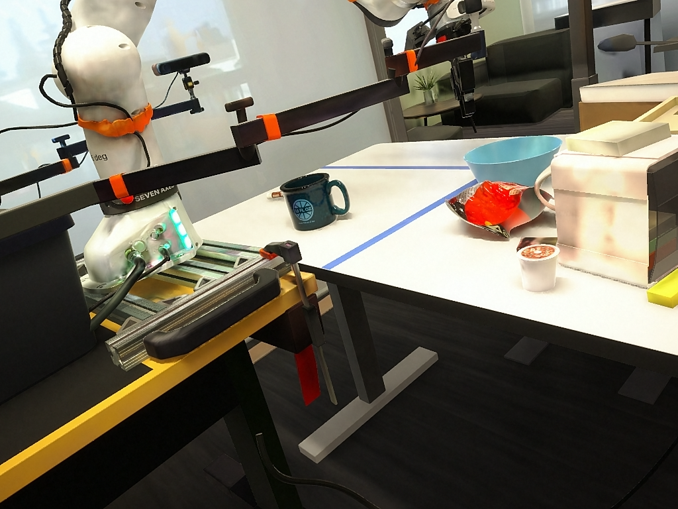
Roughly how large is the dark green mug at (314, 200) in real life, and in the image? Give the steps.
Real size ≈ 12.6 cm
Opposite edges: (288, 210), (346, 189)
Size in the image = √((346 − 288)² + (210 − 189)²) = 62 px
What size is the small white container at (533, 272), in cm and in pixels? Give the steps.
Real size ≈ 5.7 cm
Opposite edges: (537, 244), (537, 292)
Size in the image = 292 − 244 = 48 px
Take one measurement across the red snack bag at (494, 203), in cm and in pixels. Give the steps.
Real size ≈ 7.4 cm
Opposite edges: (484, 228), (503, 182)
Size in the image = √((503 − 484)² + (228 − 182)²) = 50 px
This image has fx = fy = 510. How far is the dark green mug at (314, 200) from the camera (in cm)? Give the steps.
Distance from the camera = focal length × real size ÷ size in the image = 510 × 12.6 ÷ 62 = 103.6 cm
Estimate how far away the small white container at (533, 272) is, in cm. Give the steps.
Distance from the camera = focal length × real size ÷ size in the image = 510 × 5.7 ÷ 48 = 60.6 cm
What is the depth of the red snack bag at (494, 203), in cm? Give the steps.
Distance from the camera = focal length × real size ÷ size in the image = 510 × 7.4 ÷ 50 = 75.5 cm
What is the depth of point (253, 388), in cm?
106.9
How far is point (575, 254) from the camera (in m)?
0.62
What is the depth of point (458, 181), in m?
1.08
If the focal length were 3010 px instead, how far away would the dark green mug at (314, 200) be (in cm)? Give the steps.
Distance from the camera = focal length × real size ÷ size in the image = 3010 × 12.6 ÷ 62 = 611.7 cm
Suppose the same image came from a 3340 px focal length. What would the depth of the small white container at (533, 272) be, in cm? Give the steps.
Distance from the camera = focal length × real size ÷ size in the image = 3340 × 5.7 ÷ 48 = 396.6 cm
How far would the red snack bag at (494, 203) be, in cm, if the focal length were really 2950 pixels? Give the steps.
Distance from the camera = focal length × real size ÷ size in the image = 2950 × 7.4 ÷ 50 = 436.6 cm
